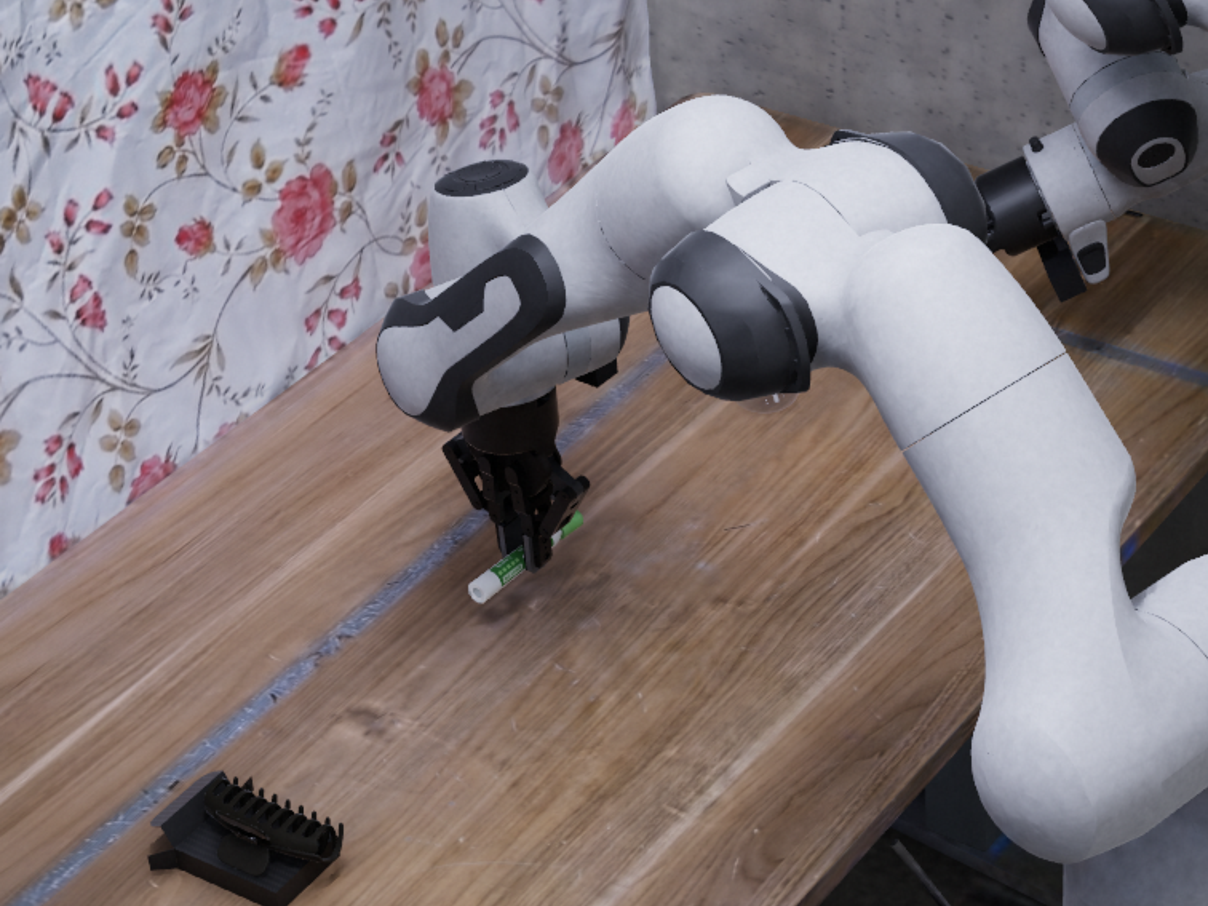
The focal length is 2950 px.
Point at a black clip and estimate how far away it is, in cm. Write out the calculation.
Position in the image: (245, 857)
Edges: (249, 875), (279, 806)
Size in pixels = √((279 − 249)² + (875 − 806)²) = 75 px
Physical size ≈ 5.6 cm
Depth = focal length × physical size ÷ size in pixels = 2950 × 5.6 ÷ 75 = 220.3 cm
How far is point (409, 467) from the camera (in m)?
2.501
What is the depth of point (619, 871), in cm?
207.5
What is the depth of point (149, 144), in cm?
240.7
